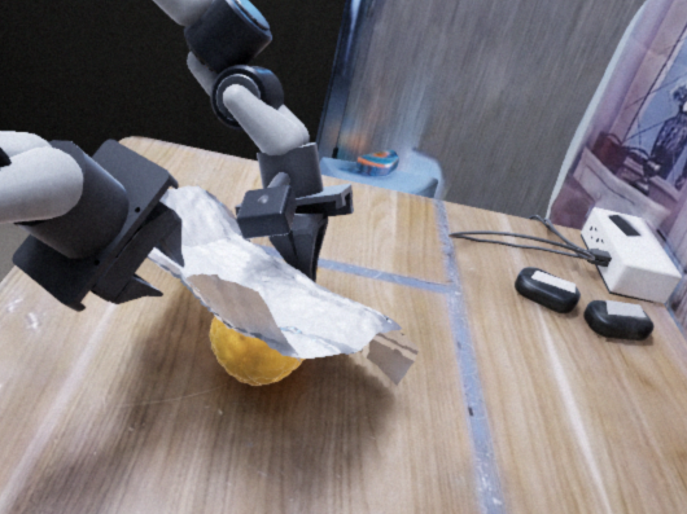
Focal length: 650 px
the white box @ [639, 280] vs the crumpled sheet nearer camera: crumpled sheet
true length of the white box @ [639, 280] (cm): 15.2
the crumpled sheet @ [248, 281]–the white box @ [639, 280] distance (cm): 51.5
